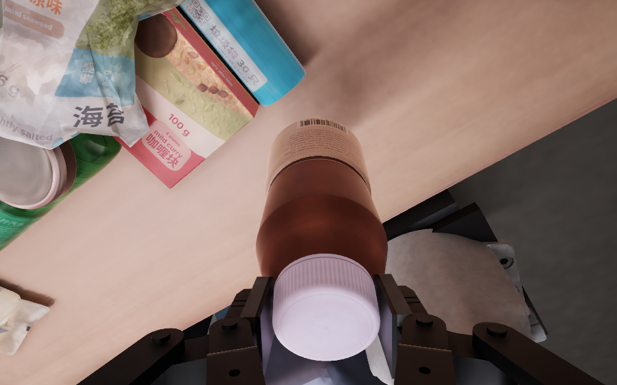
Checking: how far is the point at x=110, y=286 from my camera right now? Answer in a sentence. Answer: Along the camera's viewing axis, the point at x=110, y=286 is 412 millimeters out.
Checking: how far is the point at x=580, y=381 from my camera right now? Answer in a sentence. Answer: Along the camera's viewing axis, the point at x=580, y=381 is 83 millimeters out.
Checking: how far is the point at x=264, y=9 from my camera right now? Answer in a sentence. Answer: Along the camera's viewing axis, the point at x=264, y=9 is 277 millimeters out.
Checking: how far is the point at x=76, y=155 from my camera right now? Answer in a sentence. Answer: Along the camera's viewing axis, the point at x=76, y=155 is 273 millimeters out.
Checking: how far is the point at x=350, y=114 from my camera right now? Answer in a sentence. Answer: Along the camera's viewing axis, the point at x=350, y=114 is 316 millimeters out.
Checking: how far is the point at x=139, y=2 from my camera right now? Answer in a sentence. Answer: Along the camera's viewing axis, the point at x=139, y=2 is 216 millimeters out.
what depth is the point at x=185, y=326 at
Answer in a sentence. Answer: Along the camera's viewing axis, the point at x=185, y=326 is 443 millimeters out.
